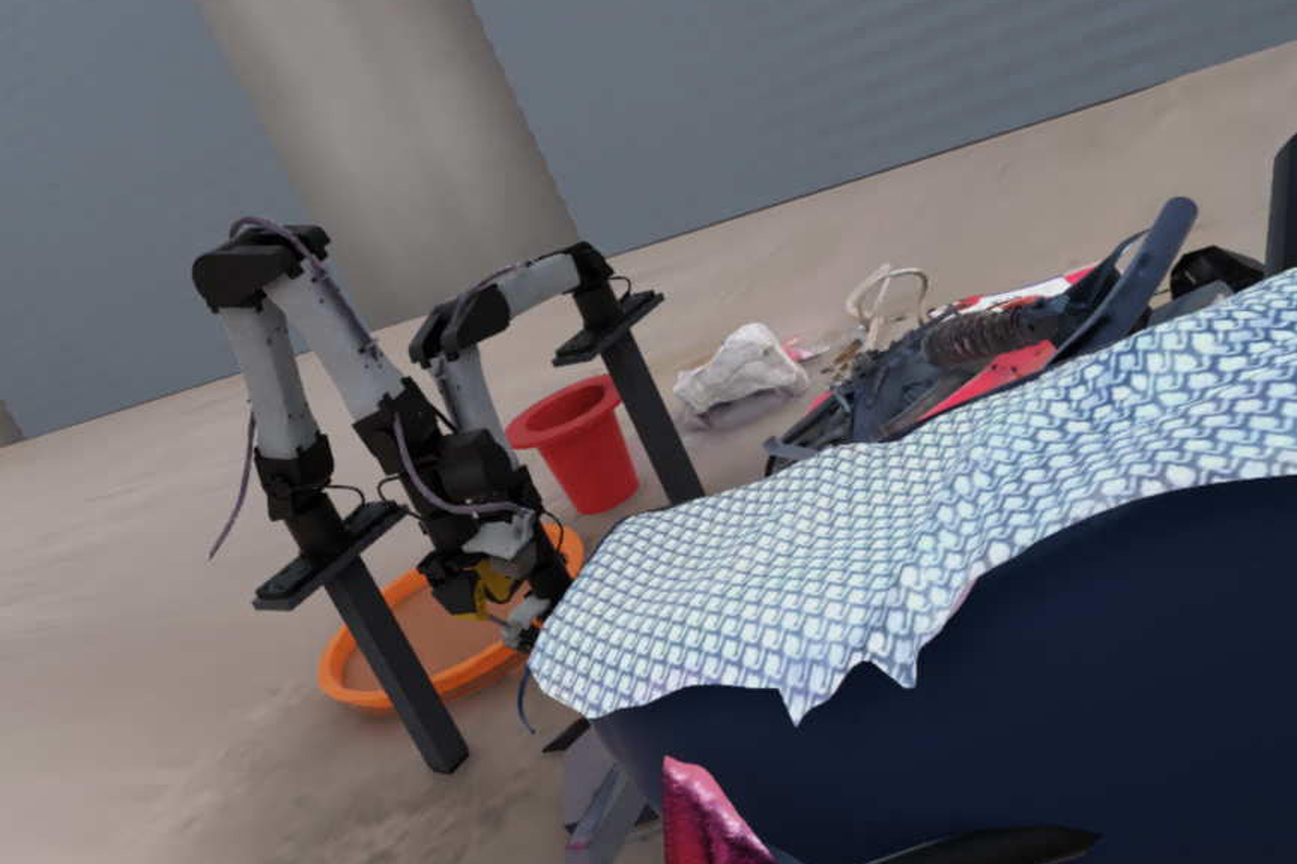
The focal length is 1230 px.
Question: Not the length, the width: how wide is the white stone block located at (759, 383) in m? Format: JSON
Answer: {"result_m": 0.14}

Question: How much does the white stone block located at (759, 383) measure along its longest side in m? Format: JSON
Answer: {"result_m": 0.21}

Question: Give me the depth of the white stone block located at (759, 383). (in m) Format: JSON
Answer: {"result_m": 2.26}

